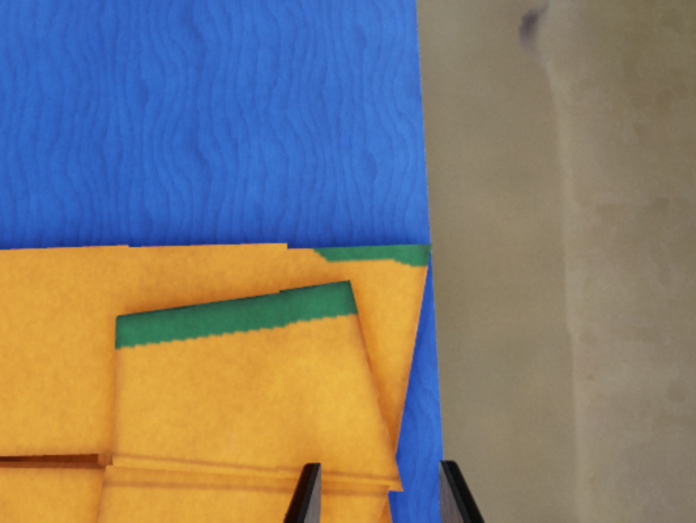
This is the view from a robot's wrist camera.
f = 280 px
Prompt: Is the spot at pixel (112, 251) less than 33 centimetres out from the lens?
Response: yes

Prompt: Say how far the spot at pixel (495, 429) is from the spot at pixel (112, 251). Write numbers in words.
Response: twenty-five centimetres

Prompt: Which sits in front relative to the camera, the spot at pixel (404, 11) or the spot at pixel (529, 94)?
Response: the spot at pixel (404, 11)

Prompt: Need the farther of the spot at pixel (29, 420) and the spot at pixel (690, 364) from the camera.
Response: the spot at pixel (690, 364)

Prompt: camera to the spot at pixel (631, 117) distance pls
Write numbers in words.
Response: twenty centimetres

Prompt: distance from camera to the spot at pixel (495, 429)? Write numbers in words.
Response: twenty centimetres

